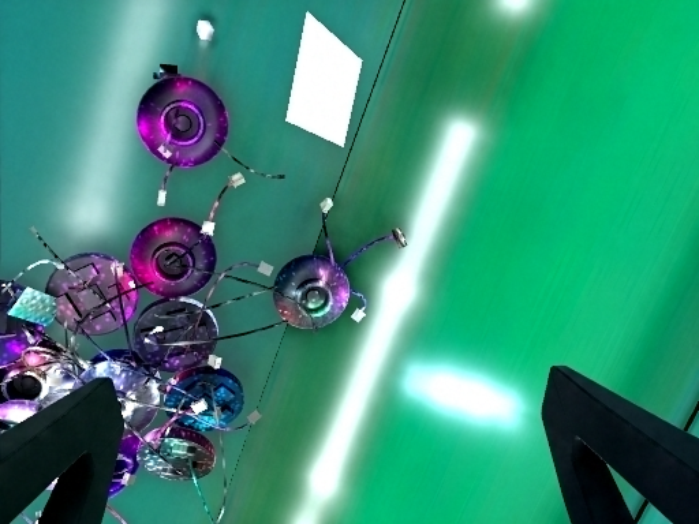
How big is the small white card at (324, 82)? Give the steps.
True span ≈ 4.8 cm
Edges: (315, 133), (334, 35)
Span in the image = √((334 − 315)² + (133 − 35)²) = 100 px
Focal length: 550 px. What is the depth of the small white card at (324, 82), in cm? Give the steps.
Distance from the camera = focal length × true span ÷ span in the image = 550 × 4.8 ÷ 100 = 26.4 cm
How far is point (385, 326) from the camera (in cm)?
32.8
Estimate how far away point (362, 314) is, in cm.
30.8
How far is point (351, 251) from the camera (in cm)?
31.0
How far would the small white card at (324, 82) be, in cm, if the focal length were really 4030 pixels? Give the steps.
Distance from the camera = focal length × true span ÷ span in the image = 4030 × 4.8 ÷ 100 = 193.4 cm
